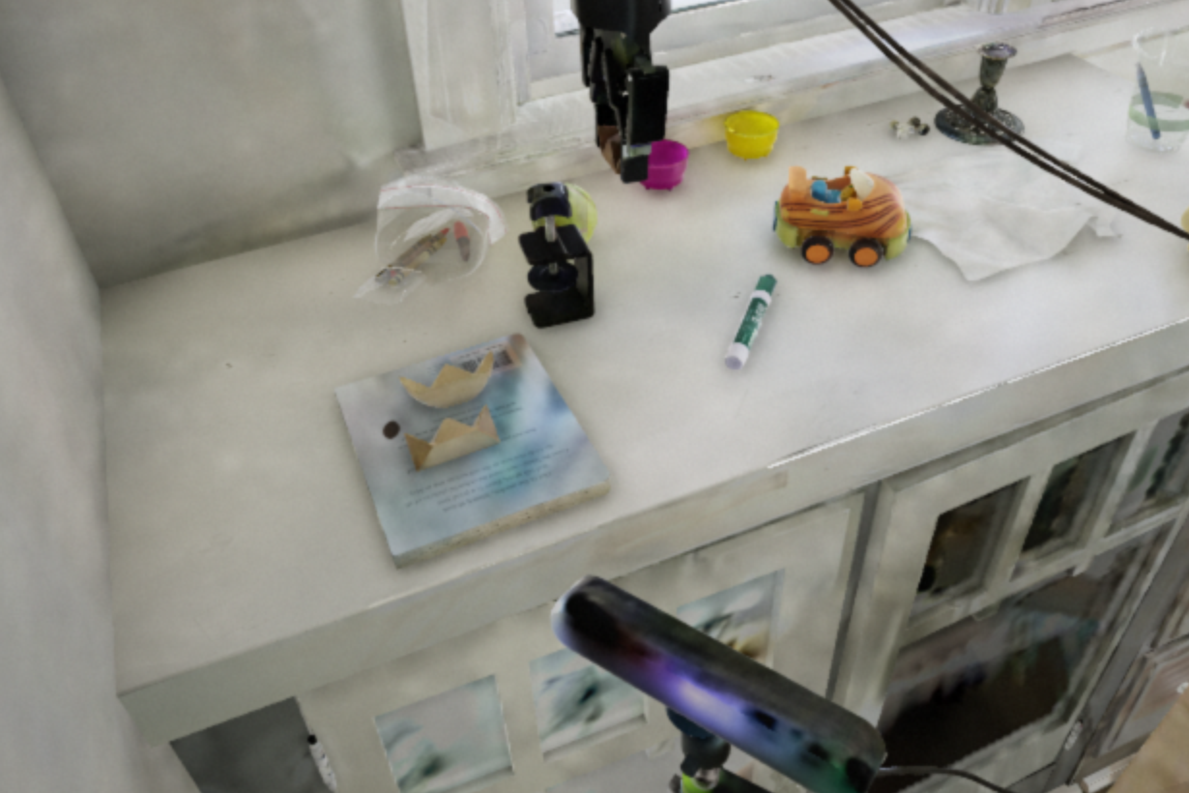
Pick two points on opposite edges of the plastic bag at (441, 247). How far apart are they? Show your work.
True size ≈ 10.2 cm
Edge pixels: (377, 230), (484, 259)
Size in pixels = √((484 − 377)² + (259 − 230)²) = 111 px
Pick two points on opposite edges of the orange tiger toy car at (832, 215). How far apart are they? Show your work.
True size ≈ 12.1 cm
Edge pixels: (773, 211), (910, 221)
Size in pixels = √((910 − 773)² + (221 − 211)²) = 137 px
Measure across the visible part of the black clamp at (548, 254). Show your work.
True size ≈ 5.2 cm
Edge pixels: (526, 257), (589, 251)
Size in pixels = √((589 − 526)² + (257 − 251)²) = 63 px
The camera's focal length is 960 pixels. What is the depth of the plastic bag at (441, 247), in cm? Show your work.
Distance = focal length × true size / size in pixels = 960 × 10.2 / 111 = 88.2 cm
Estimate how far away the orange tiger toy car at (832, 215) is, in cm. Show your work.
Distance = focal length × true size / size in pixels = 960 × 12.1 / 137 = 84.8 cm
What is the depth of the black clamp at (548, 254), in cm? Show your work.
Distance = focal length × true size / size in pixels = 960 × 5.2 / 63 = 79.2 cm
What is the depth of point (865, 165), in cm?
101.8
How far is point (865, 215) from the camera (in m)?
0.854
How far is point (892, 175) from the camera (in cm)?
99.9
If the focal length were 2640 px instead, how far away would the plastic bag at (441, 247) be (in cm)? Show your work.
Distance = focal length × true size / size in pixels = 2640 × 10.2 / 111 = 242.6 cm
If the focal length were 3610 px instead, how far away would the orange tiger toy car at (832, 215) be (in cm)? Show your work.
Distance = focal length × true size / size in pixels = 3610 × 12.1 / 137 = 318.8 cm
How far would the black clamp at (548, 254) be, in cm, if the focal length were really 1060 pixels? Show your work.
Distance = focal length × true size / size in pixels = 1060 × 5.2 / 63 = 87.5 cm
